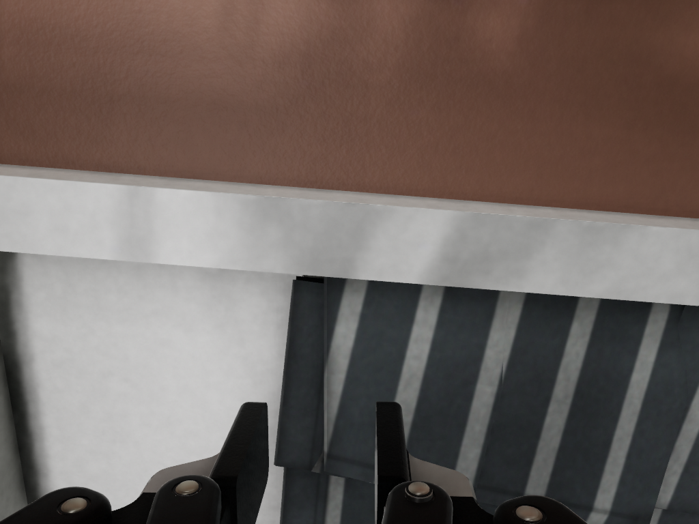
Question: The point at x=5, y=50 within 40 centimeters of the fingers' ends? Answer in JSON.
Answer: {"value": true}

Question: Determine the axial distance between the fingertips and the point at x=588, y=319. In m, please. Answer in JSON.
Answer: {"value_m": 0.064}

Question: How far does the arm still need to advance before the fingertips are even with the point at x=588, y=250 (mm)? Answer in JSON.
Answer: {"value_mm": 21}

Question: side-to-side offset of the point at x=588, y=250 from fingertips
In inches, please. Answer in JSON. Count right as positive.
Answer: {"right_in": 2.8}

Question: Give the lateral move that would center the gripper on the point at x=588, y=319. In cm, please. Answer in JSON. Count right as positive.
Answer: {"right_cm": 8.8}

